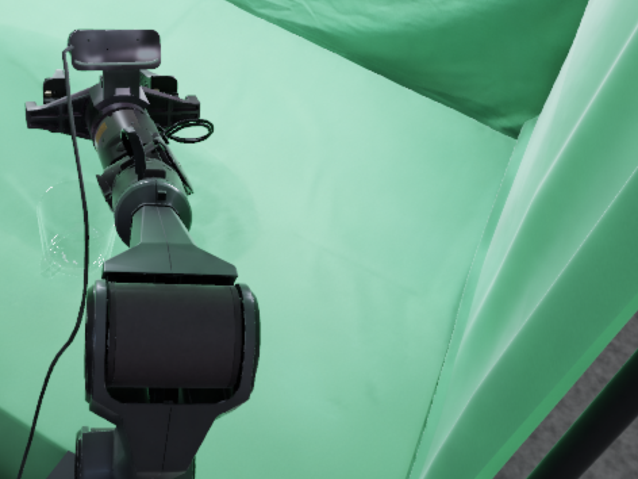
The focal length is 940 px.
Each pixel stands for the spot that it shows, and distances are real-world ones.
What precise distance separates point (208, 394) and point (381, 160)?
77.9 cm

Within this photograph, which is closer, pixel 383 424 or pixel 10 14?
pixel 383 424

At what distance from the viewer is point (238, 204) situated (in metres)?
1.186

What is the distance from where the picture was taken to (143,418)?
0.530 m

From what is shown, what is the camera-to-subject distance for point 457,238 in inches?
48.49

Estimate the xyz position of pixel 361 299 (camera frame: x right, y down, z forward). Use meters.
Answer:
(0.050, 0.072, 1.132)

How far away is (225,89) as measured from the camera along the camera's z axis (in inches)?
51.98

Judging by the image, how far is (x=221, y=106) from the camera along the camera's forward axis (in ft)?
4.255

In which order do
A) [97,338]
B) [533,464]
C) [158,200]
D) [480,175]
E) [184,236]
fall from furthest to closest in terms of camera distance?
[533,464]
[480,175]
[158,200]
[184,236]
[97,338]

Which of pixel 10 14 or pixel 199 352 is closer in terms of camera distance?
pixel 199 352

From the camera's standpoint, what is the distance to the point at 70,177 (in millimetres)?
1154

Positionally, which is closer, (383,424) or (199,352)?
(199,352)

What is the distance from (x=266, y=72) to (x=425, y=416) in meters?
0.572

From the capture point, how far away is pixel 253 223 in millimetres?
1171

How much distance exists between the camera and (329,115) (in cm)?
133.2

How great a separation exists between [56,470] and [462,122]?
0.777 m

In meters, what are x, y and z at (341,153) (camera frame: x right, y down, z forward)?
(0.030, -0.117, 1.288)

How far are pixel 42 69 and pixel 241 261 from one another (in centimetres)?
40.8

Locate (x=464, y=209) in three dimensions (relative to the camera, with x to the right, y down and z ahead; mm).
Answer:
(192, -40, 1270)

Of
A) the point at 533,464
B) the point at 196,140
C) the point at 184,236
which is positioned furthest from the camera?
the point at 533,464

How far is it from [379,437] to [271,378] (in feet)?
0.434

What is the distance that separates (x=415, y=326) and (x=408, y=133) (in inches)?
13.22

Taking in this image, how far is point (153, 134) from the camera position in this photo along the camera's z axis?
788 millimetres
